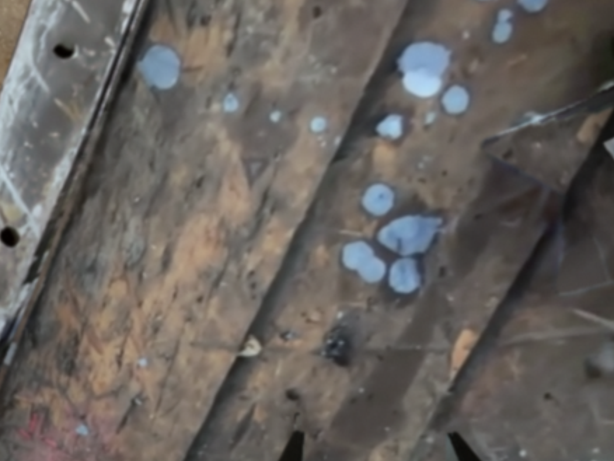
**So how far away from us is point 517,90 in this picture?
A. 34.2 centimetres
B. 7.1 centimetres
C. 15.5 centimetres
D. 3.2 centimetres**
C. 15.5 centimetres

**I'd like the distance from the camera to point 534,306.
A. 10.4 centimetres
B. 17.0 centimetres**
B. 17.0 centimetres

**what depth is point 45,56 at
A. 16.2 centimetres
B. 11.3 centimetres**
A. 16.2 centimetres

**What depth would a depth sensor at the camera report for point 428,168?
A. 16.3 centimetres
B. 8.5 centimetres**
A. 16.3 centimetres

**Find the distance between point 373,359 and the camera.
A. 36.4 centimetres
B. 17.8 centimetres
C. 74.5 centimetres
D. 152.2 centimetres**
B. 17.8 centimetres

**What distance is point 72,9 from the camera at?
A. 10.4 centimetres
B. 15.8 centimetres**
B. 15.8 centimetres

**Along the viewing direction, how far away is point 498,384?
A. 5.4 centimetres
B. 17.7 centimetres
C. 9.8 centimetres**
B. 17.7 centimetres

